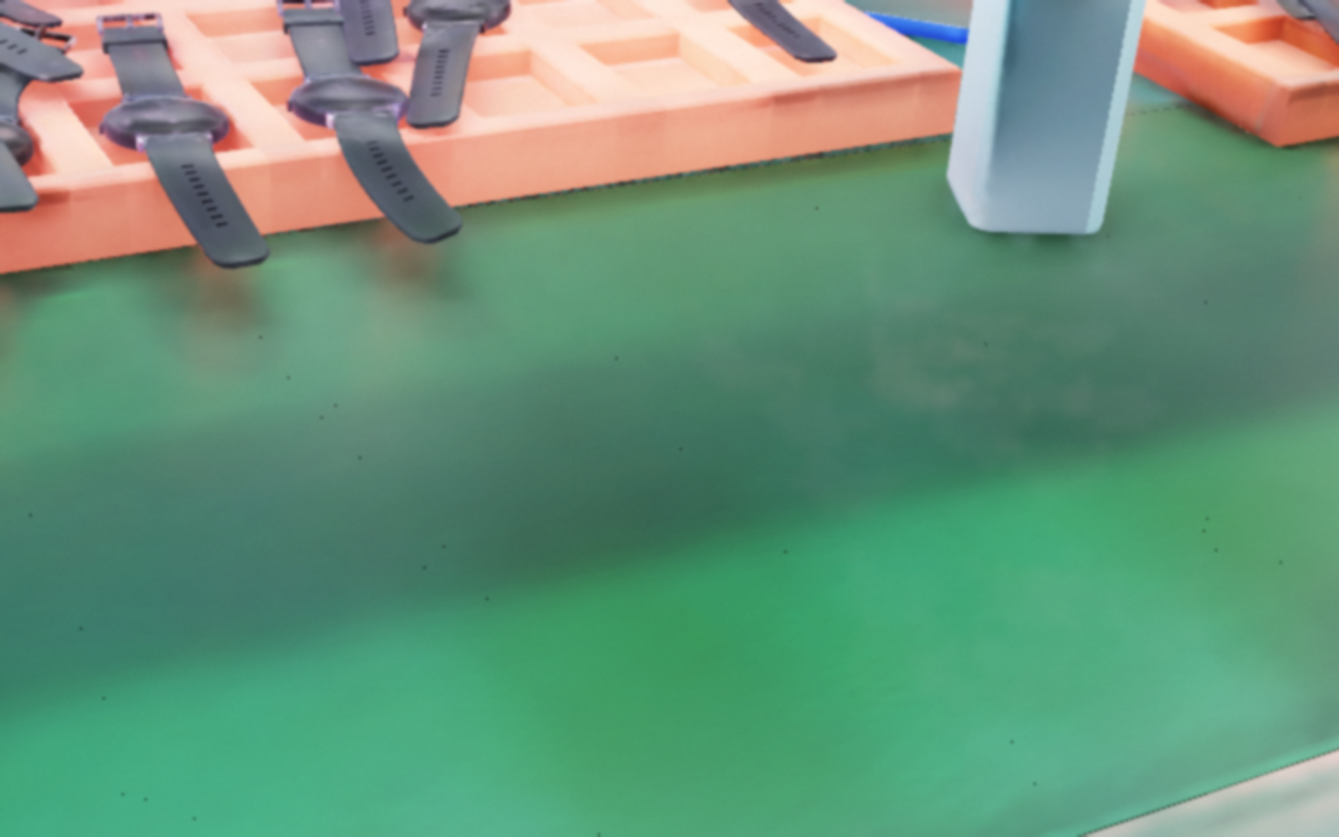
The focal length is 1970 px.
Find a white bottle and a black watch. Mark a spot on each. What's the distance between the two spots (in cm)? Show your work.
White bottle: at (1038, 135), depth ≈ 74.8 cm
Black watch: at (801, 37), depth ≈ 85.0 cm
Gap in the image plane ≈ 10.1 cm
Depth gap = 85.0 − 74.8 = 10.2 cm
Total distance = √(gap in the image plane² + depth gap²) = √(10.1² + 10.2²) = 14.4 cm
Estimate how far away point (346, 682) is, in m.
0.500
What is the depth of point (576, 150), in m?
0.769
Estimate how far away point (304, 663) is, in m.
0.506
